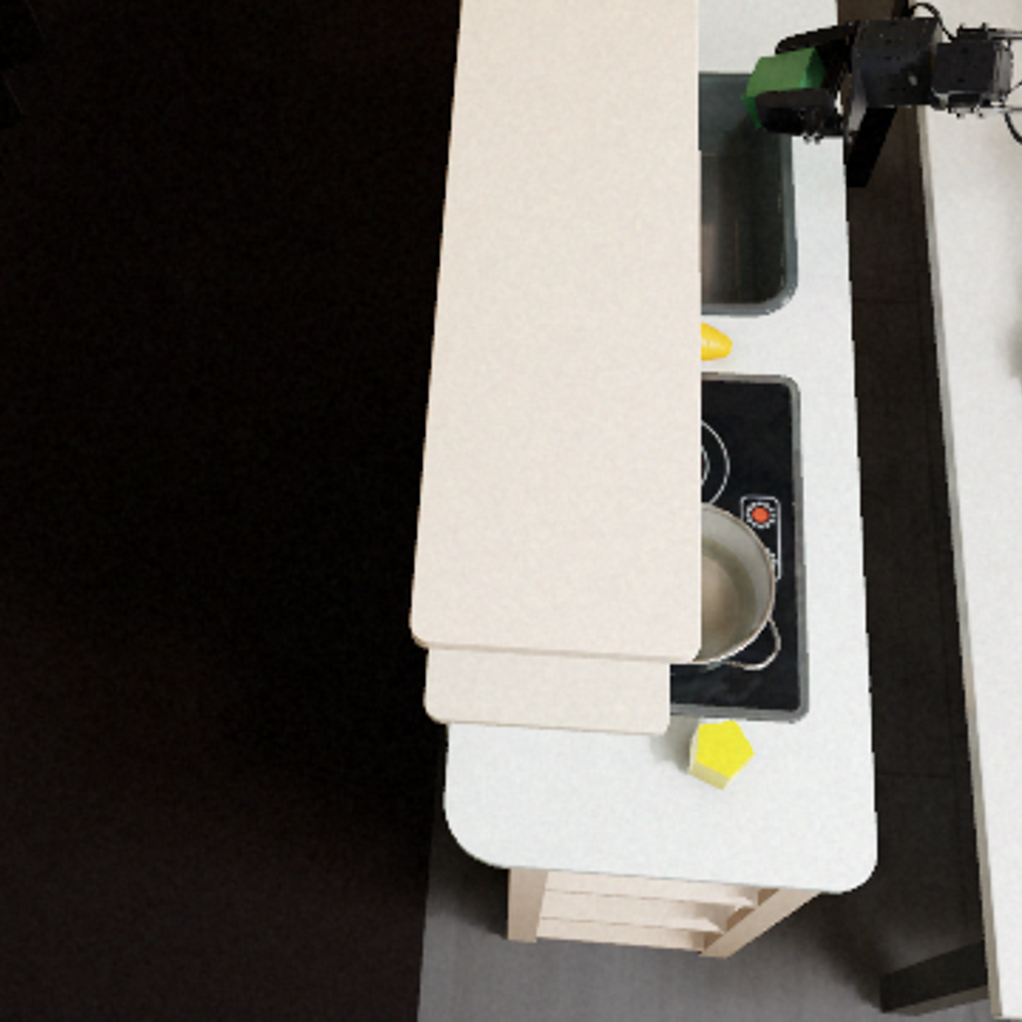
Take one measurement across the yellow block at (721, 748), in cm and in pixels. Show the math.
Actual size ~ 5.0 cm
Opposite edges: (704, 783), (735, 721)
Size in the image = sqrt((735 - 704)**2 + (783 - 721)**2) = 69 px
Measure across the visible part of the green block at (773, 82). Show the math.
Actual size ~ 5.2 cm
Opposite edges: (744, 102), (817, 53)
Size in the image = sqrt((817 - 744)**2 + (102 - 53)**2) = 88 px
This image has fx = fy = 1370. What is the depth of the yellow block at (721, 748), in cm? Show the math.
Distance from the camera = focal length * actual size / size in the image = 1370 * 5.0 / 69 = 99.3 cm
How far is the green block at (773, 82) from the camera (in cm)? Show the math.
Distance from the camera = focal length * actual size / size in the image = 1370 * 5.2 / 88 = 81.0 cm
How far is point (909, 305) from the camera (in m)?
1.71
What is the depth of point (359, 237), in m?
1.81
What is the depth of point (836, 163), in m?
1.14
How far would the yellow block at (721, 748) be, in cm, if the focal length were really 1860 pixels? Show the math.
Distance from the camera = focal length * actual size / size in the image = 1860 * 5.0 / 69 = 134.8 cm
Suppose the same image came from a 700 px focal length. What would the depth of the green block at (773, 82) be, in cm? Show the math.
Distance from the camera = focal length * actual size / size in the image = 700 * 5.2 / 88 = 41.4 cm
